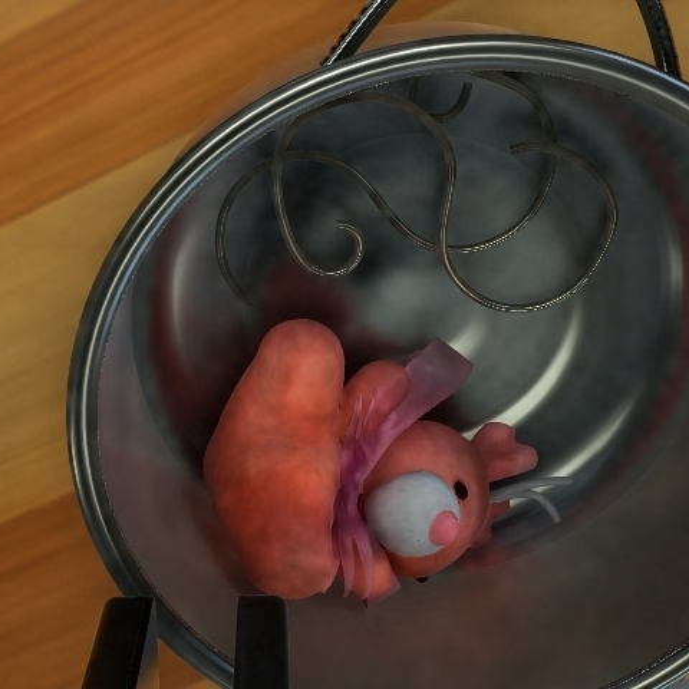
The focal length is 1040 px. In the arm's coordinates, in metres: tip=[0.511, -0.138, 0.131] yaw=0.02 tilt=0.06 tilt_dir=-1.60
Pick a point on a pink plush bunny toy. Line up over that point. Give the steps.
Pink plush bunny toy: at (310, 480)
Where the gripper would land: (215, 481)
Error right in the picture ≈ 0.018 m
Error up in the picture ≈ 0.006 m
Picture right, in the arm's axes = (cos(yaw), sin(yaw)) = (cos(0.02), sin(0.02)) = (1.000, 0.020)
Picture up, in the arm's axes = (-sin(yaw), cos(yaw)) = (-0.020, 1.000)
Move = error right × picture right + error up × picture up = 0.018 × (1.000, 0.020) + 0.006 × (-0.020, 1.000) = (0.018, 0.006) m
New position = tip + move = (0.511, -0.138) + (0.018, 0.006) = (0.529, -0.132) m
Length of the move = √(0.018² + 0.006²) = 0.019 m
Lined up before moving (within 0.02 m)? 0.019 < 0.02, so yes
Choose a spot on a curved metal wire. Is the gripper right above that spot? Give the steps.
Curved metal wire: at (315, 269)
Where the gripper would land: (215, 481)
Error right in the picture ≈ 0.020 m
Error up in the picture ≈ 0.037 m
Picture right, in the arm's axes = (cos(yaw), sin(yaw)) = (cos(0.02), sin(0.02)) = (1.000, 0.020)
Picture up, in the arm's axes = (-sin(yaw), cos(yaw)) = (-0.020, 1.000)
Move = error right × picture right + error up × picture up = 0.020 × (1.000, 0.020) + 0.037 × (-0.020, 1.000) = (0.019, 0.037) m
New position = tip + move = (0.511, -0.138) + (0.019, 0.037) = (0.530, -0.101) m
Length of the move = √(0.019² + 0.037²) = 0.042 m
Lined up (within 0.02 m)? 0.042 ≥ 0.02, so no
